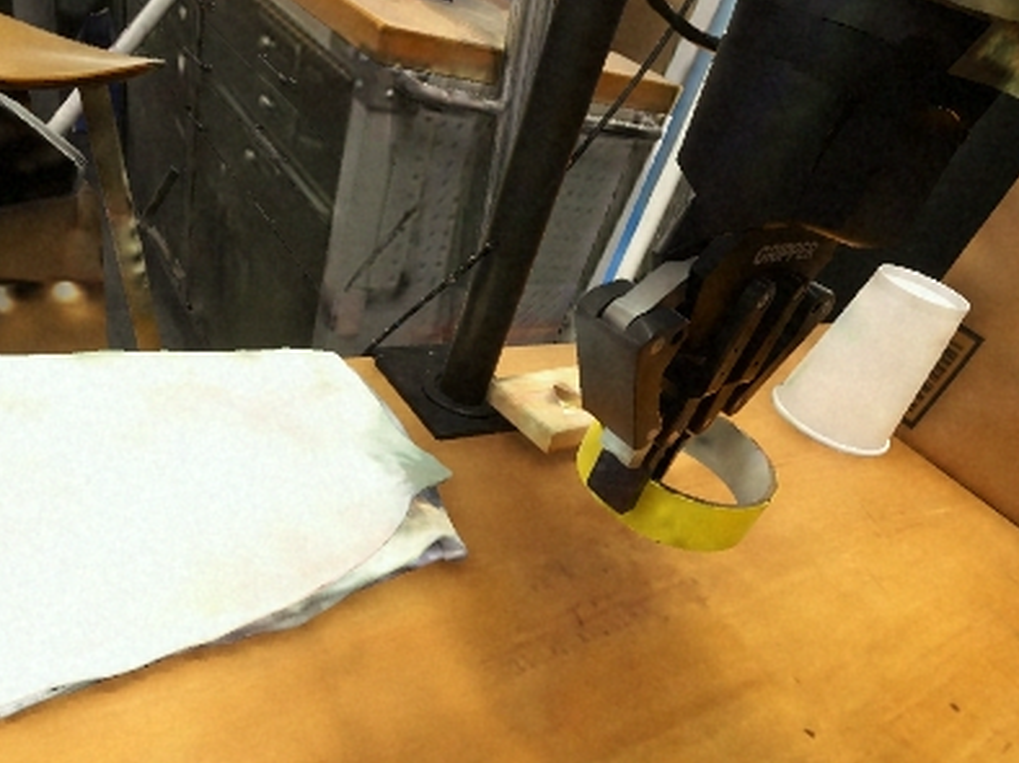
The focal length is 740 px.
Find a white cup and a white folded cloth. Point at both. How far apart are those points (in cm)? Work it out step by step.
White cup: pixel (865, 353), depth: about 48.5 cm
White folded cloth: pixel (262, 515), depth: about 29.6 cm
Difference in the image plane: about 36.1 cm
Depth difference = 48.5 - 29.6 = 18.9 cm
Distance = sqrt(difference in the image plane^2 + depth difference^2) = sqrt(36.1^2 + 18.9^2) = 40.7 cm
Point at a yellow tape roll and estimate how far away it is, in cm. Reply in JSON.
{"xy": [746, 482], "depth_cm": 34.1}
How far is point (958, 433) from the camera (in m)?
0.519
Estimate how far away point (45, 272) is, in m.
0.696
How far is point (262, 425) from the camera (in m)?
0.335
